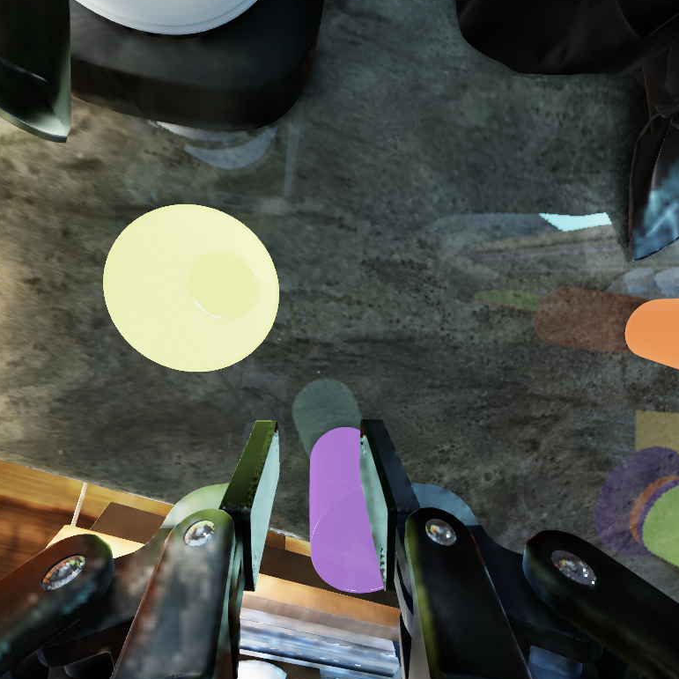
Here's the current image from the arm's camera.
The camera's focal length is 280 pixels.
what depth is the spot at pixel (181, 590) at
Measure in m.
It's 0.041 meters away.
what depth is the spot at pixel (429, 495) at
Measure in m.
It's 0.070 meters away.
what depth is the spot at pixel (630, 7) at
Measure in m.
It's 0.211 meters away.
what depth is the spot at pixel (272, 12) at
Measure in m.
It's 0.149 meters away.
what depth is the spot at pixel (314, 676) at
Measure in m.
It's 0.403 meters away.
